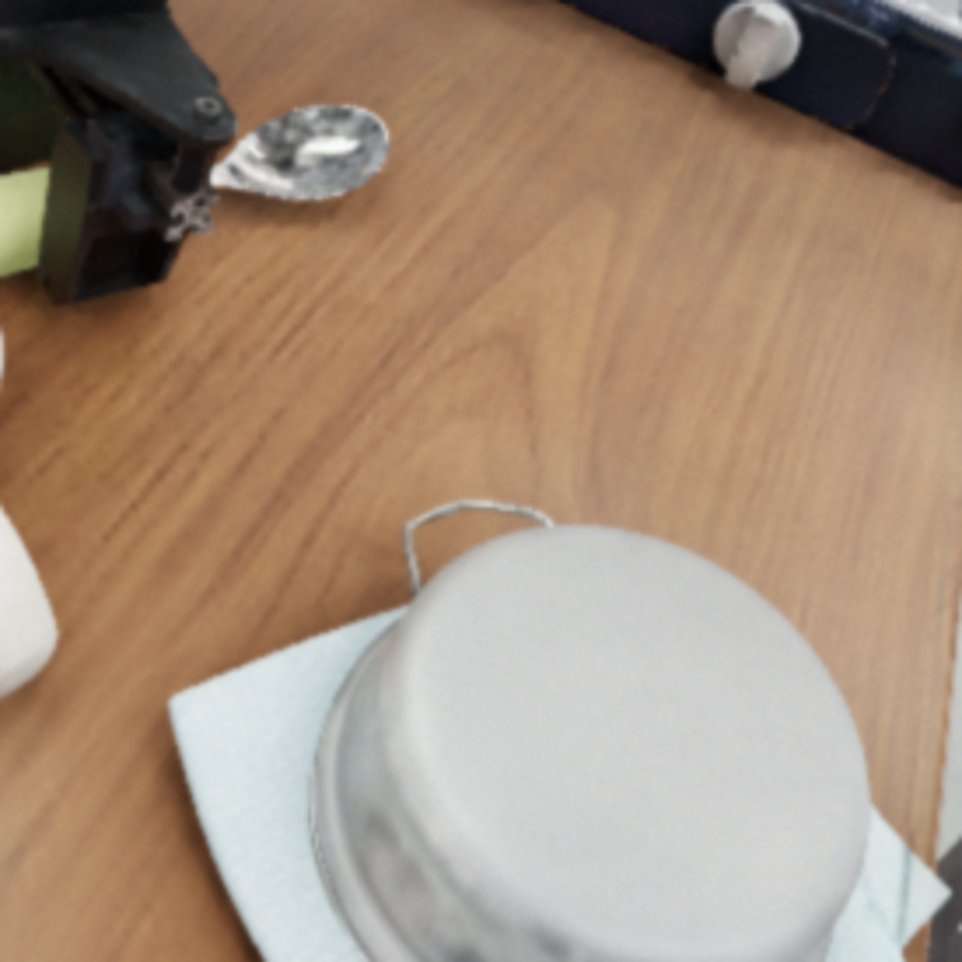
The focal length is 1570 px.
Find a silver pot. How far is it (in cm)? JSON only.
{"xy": [494, 813], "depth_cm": 24.0}
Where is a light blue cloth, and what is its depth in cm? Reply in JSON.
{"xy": [243, 736], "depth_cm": 26.9}
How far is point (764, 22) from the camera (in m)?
0.49
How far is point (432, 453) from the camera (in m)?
0.35
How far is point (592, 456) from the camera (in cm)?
36.7
